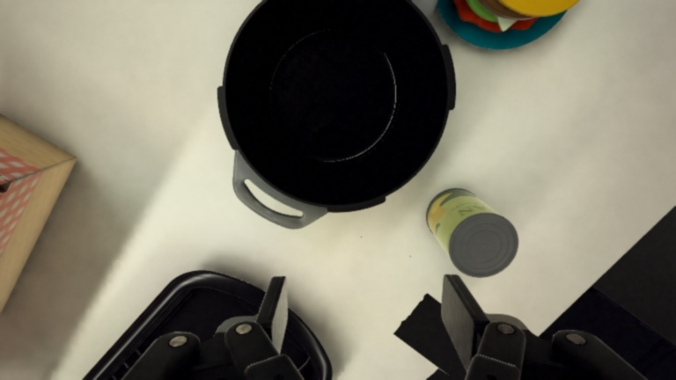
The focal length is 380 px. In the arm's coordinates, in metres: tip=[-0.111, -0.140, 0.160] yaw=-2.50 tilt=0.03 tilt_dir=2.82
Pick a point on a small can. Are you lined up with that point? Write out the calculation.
Small can: at (474, 222)
Going straight down, the gripper lands at: (349, 205)
Error right in the picture ≈ 0.075 m
Error up in the picture ≈ 0.008 m, ignoring height (the point only appears below the landing spot because of the viewpoint)
Picture right, in the arm's axes = (cos(yaw), sin(yaw)) = (cos(-2.50), sin(-2.50)) = (-0.801, -0.598)
Picture up, in the arm's axes = (-sin(yaw), cos(yaw)) = (0.598, -0.801)
Move = error right × picture right + error up × picture up = 0.075 × (-0.801, -0.598) + 0.008 × (0.598, -0.801) = (-0.055, -0.051) m
Target = tip + move = (-0.111, -0.140) + (-0.055, -0.051) = (-0.166, -0.191) m
Length of the move = √((-0.055)² + (-0.051)²) = 0.075 m
Lined up (within 0.02 m)? 0.075 ≥ 0.02, so no
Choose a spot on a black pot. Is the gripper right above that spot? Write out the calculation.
Black pot: at (324, 114)
Going straight down, the gripper lands at: (349, 205)
Error right in the picture ≈ -0.019 m
Error up in the picture ≈ 0.069 m
Picture right, in the arm's axes = (cos(yaw), sin(yaw)) = (cos(-2.50), sin(-2.50)) = (-0.801, -0.598)
Picture up, in the arm's axes = (-sin(yaw), cos(yaw)) = (0.598, -0.801)
Move = error right × picture right + error up × picture up = -0.019 × (-0.801, -0.598) + 0.069 × (0.598, -0.801) = (0.056, -0.044) m
Target = tip + move = (-0.111, -0.140) + (0.056, -0.044) = (-0.055, -0.184) m
Length of the move = √(0.056² + (-0.044)²) = 0.071 m
Lined up (within 0.02 m)? 0.071 ≥ 0.02, so no
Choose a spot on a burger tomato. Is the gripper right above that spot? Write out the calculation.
Burger tomato: at (462, 13)
Going straight down, the gripper lands at: (349, 205)
Error right in the picture ≈ 0.069 m
Error up in the picture ≈ 0.134 m
Picture right, in the arm's axes = (cos(yaw), sin(yaw)) = (cos(-2.50), sin(-2.50)) = (-0.801, -0.598)
Picture up, in the arm's axes = (-sin(yaw), cos(yaw)) = (0.598, -0.801)
Move = error right × picture right + error up × picture up = 0.069 × (-0.801, -0.598) + 0.134 × (0.598, -0.801) = (0.025, -0.149) m
Target = tip + move = (-0.111, -0.140) + (0.025, -0.149) = (-0.086, -0.289) m
Length of the move = √(0.025² + (-0.149)²) = 0.151 m
Lined up (within 0.02 m)? 0.151 ≥ 0.02, so no
